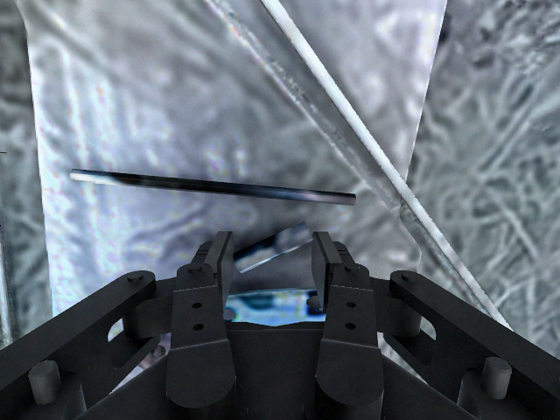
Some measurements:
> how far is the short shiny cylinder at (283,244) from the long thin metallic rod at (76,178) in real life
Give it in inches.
3.9
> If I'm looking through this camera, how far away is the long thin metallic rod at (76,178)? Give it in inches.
5.7
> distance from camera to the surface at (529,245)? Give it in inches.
7.9
